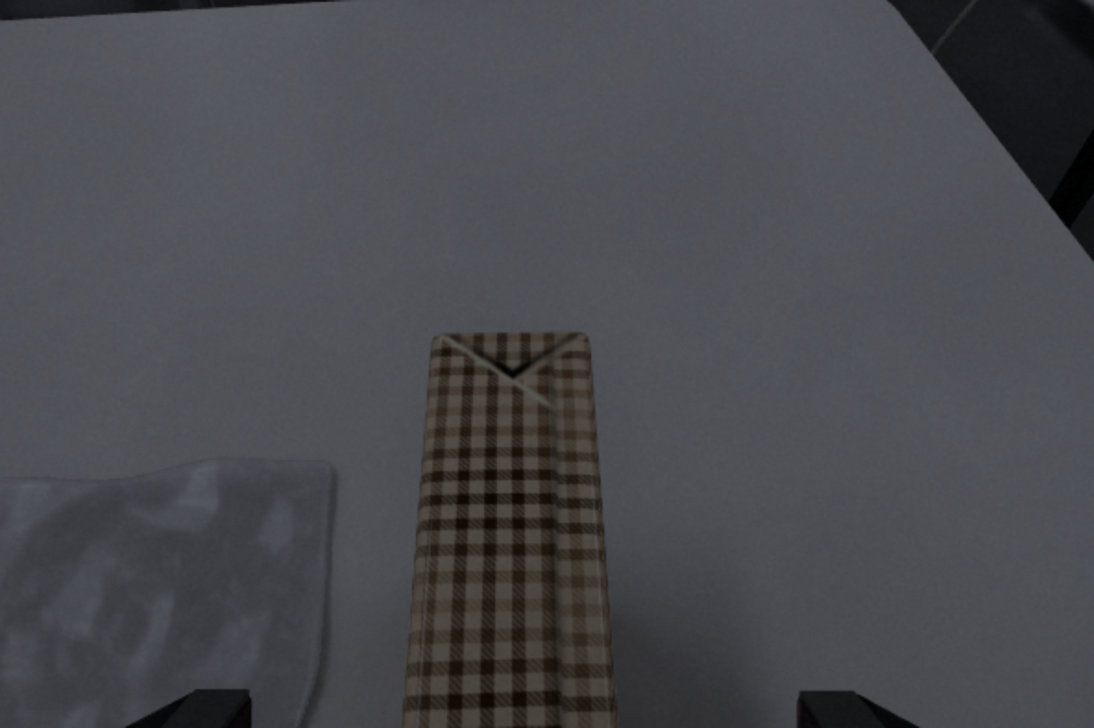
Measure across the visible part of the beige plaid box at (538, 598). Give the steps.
Physical size ≈ 3.0 cm
Opposite edges: (410, 598), (609, 598)
Size in pixels = 609 − 410 = 199 px
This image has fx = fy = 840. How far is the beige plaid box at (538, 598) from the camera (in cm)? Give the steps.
Distance = focal length × physical size / size in pixels = 840 × 3.0 / 199 = 12.7 cm
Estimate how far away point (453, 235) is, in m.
0.33
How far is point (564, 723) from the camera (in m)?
0.11
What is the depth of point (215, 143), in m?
0.37
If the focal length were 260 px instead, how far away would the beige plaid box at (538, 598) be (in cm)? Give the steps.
Distance = focal length × physical size / size in pixels = 260 × 3.0 / 199 = 3.9 cm
